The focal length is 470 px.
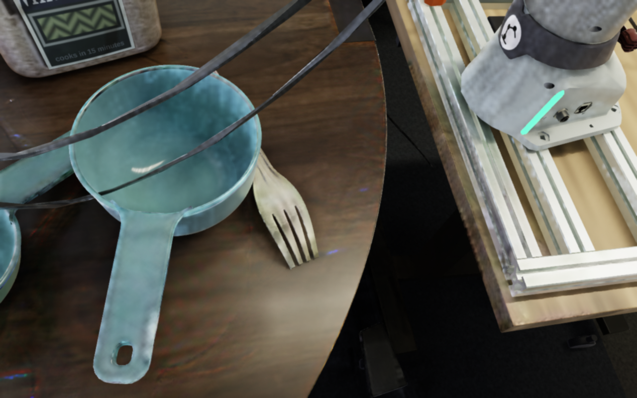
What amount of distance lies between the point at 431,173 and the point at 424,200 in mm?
113

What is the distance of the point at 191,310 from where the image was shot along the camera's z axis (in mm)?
248

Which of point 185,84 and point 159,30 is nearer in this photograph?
point 185,84

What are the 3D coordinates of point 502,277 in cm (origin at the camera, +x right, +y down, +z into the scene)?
(21.5, 9.2, 54.9)

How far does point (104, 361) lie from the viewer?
0.186 metres

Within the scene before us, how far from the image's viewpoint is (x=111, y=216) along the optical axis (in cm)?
26.7

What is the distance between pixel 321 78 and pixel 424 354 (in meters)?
1.161

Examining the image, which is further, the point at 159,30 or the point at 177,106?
the point at 159,30

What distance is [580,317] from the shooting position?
548mm

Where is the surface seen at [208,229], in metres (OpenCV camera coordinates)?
(-0.063, 0.018, 0.271)

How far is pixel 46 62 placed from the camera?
293 mm

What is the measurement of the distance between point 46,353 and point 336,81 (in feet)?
0.797

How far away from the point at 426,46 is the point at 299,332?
0.578 metres

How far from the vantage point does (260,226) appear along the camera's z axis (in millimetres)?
277

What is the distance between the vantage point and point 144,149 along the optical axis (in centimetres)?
28.1

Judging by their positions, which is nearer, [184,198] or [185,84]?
[185,84]

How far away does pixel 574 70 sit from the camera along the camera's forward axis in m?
0.530

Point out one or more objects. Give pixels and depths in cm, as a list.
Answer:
- small utensil [269,201]: 26.9 cm
